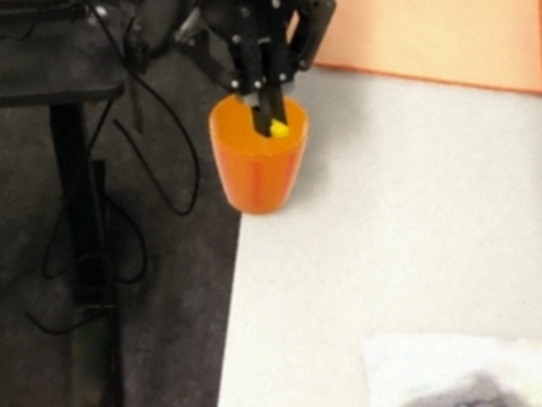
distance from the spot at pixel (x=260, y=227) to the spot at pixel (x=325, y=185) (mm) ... 75
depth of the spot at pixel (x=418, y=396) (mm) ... 656
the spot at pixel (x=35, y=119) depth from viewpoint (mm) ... 2178
